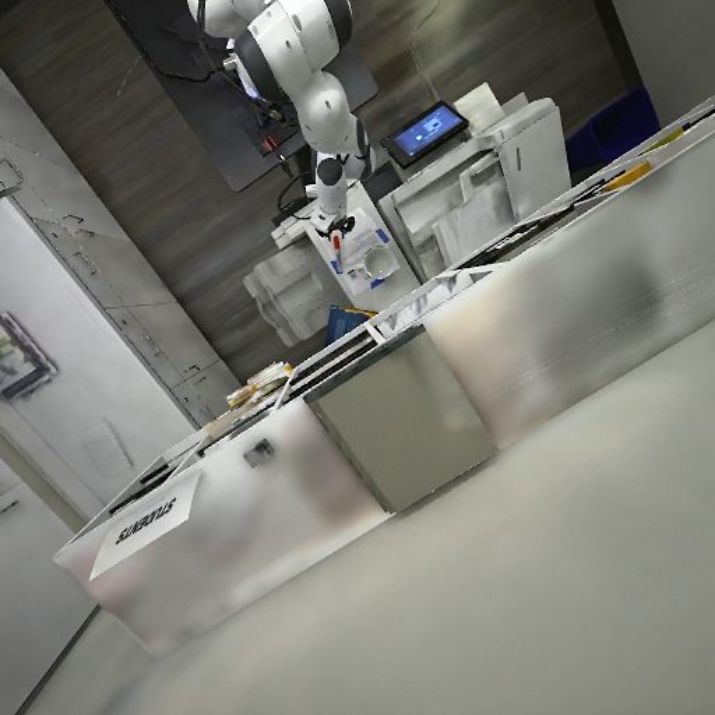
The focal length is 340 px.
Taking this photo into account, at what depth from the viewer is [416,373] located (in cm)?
59.6

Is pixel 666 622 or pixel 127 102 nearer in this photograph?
pixel 666 622

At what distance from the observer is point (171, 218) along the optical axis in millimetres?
2188

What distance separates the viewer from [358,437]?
0.614 metres

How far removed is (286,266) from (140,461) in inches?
45.14

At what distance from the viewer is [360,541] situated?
676mm

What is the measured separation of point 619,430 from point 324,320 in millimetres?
1089

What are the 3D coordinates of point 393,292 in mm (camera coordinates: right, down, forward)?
(145, -264, 1390)

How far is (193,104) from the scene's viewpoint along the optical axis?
1.124m

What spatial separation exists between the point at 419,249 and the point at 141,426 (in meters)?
1.446

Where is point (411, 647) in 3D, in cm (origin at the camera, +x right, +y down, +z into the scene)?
(7.0, 37.8, 44.5)

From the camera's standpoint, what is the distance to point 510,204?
117.3 centimetres

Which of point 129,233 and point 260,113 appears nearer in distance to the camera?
point 260,113

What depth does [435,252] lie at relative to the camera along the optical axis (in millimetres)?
1238

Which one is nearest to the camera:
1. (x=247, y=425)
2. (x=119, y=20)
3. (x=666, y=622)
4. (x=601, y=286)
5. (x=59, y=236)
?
(x=666, y=622)

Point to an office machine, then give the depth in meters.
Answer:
(541,140), 1.054 meters

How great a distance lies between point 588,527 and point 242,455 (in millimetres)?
554

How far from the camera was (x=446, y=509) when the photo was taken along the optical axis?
2.035 ft
